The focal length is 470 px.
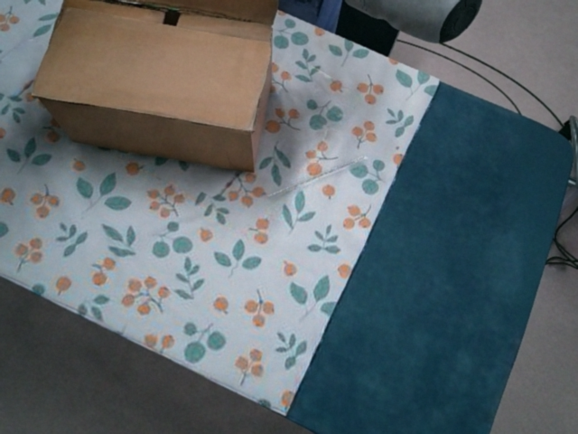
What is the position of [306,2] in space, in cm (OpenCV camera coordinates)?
(4.4, -53.4, 117.4)

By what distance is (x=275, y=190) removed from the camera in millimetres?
865

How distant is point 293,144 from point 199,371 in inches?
17.16

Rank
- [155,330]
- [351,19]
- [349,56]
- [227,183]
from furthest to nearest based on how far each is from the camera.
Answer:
[351,19]
[349,56]
[227,183]
[155,330]

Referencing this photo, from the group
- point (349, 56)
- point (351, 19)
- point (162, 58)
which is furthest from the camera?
point (351, 19)

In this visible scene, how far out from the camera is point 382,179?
880 millimetres

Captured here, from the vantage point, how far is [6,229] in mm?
826

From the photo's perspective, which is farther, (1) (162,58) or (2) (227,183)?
(2) (227,183)

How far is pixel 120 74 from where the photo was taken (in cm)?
72.3

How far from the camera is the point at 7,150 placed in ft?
2.831

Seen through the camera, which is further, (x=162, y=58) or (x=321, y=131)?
(x=321, y=131)

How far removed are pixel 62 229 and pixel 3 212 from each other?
11.1 cm

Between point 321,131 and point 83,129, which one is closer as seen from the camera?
point 83,129

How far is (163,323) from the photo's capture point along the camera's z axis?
795 mm

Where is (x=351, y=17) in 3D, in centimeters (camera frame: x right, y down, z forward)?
(14.2, -45.1, 106.9)

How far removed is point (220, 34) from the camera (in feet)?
2.477

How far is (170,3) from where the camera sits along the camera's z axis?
0.758 metres

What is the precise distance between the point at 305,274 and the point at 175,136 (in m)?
0.321

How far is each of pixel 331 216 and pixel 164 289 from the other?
1.052 ft

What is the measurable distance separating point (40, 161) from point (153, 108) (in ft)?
0.969

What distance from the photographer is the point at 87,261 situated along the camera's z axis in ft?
2.679

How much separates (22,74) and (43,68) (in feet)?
0.764

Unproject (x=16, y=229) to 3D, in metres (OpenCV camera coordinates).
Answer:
(-0.477, 0.021, 0.826)
